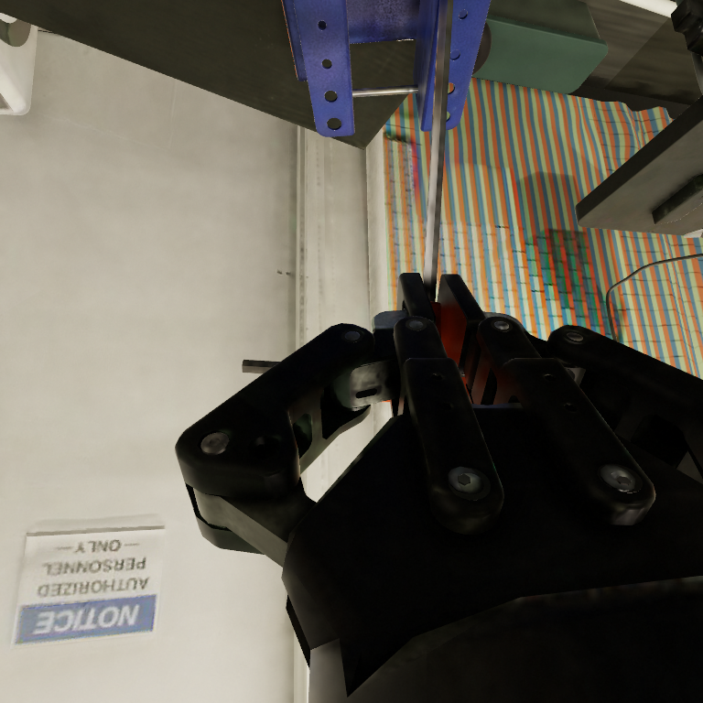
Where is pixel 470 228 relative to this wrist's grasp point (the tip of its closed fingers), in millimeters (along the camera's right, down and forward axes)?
(287, -304, 959)

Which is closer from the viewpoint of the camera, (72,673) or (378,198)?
(378,198)

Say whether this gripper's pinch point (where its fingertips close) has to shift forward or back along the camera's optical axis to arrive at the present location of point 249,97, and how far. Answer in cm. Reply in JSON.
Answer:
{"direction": "forward", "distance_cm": 18.5}

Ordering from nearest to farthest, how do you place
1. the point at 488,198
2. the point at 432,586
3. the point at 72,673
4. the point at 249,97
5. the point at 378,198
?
the point at 432,586
the point at 249,97
the point at 378,198
the point at 72,673
the point at 488,198

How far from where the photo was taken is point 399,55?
1.036 ft

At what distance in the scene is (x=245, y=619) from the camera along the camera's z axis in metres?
0.973

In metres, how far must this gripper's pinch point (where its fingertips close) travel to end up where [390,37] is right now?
0.243

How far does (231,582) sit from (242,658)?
0.160m

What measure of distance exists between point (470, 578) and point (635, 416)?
70mm

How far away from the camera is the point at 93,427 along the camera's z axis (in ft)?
3.302

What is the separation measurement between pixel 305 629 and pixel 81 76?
1.636 m

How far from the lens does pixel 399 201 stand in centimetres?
109.5

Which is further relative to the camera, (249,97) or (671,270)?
(671,270)

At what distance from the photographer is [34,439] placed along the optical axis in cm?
97.4

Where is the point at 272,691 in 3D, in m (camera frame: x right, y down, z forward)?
(-0.177, 0.760, 0.948)

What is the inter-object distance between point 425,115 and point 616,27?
153.2cm

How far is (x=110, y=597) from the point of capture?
92.6cm

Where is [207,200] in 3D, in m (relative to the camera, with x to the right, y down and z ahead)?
(-0.413, -0.432, 1.216)

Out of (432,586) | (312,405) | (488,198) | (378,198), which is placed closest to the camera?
(432,586)

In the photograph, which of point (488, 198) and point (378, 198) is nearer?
point (378, 198)

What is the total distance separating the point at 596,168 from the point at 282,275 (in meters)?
0.995

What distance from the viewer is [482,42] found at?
1090 millimetres

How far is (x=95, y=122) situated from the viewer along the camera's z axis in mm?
1204

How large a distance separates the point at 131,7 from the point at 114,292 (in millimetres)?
945

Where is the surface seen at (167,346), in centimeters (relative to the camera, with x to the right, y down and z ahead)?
(-47.4, -1.3, 109.0)

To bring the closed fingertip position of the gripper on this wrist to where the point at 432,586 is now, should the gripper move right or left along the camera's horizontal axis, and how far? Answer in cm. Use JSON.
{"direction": "left", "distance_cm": 1.7}

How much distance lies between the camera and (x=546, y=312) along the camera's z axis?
110.5 cm
